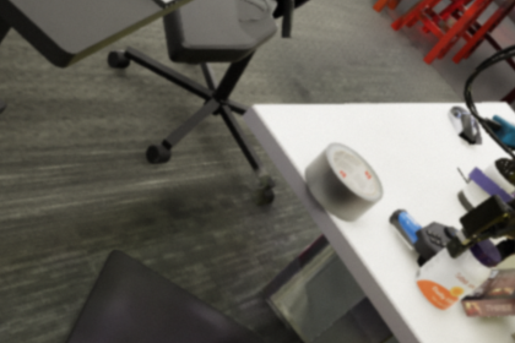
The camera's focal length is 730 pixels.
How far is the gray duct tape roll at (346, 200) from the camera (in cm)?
98.0
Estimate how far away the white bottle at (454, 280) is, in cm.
92.0
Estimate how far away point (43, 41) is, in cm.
84.2
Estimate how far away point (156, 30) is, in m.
2.62
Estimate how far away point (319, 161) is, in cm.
99.0
